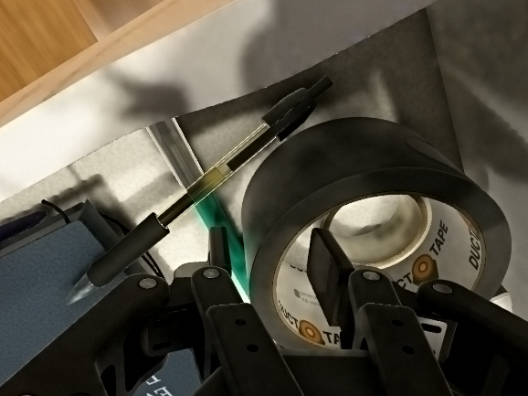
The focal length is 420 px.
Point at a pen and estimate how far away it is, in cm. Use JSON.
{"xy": [132, 246], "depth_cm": 17.1}
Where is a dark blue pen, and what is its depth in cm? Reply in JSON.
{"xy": [5, 229], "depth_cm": 19.7}
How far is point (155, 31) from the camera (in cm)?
9.4
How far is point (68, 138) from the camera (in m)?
0.105
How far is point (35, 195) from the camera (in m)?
0.196
